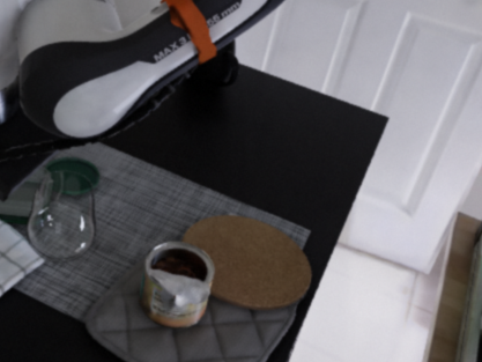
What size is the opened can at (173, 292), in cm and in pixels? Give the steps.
Real size ≈ 10.5 cm
Endpoints: (165, 327), (185, 243)
Size in the image = √((185 - 165)² + (327 - 243)²) = 86 px
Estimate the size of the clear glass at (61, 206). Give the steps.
Real size ≈ 11.7 cm
Endpoints: (61, 170), (61, 262)
Size in the image = 262 - 170 = 92 px
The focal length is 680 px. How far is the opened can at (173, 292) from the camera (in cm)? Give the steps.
Distance = focal length × real size / size in the image = 680 × 10.5 / 86 = 83.0 cm
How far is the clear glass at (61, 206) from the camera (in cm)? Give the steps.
Distance = focal length × real size / size in the image = 680 × 11.7 / 92 = 86.5 cm
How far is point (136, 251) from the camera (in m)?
0.941
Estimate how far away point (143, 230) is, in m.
0.979
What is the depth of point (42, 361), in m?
0.772
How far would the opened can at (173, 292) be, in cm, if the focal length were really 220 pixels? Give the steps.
Distance = focal length × real size / size in the image = 220 × 10.5 / 86 = 26.9 cm
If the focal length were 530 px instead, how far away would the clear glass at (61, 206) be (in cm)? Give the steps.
Distance = focal length × real size / size in the image = 530 × 11.7 / 92 = 67.4 cm
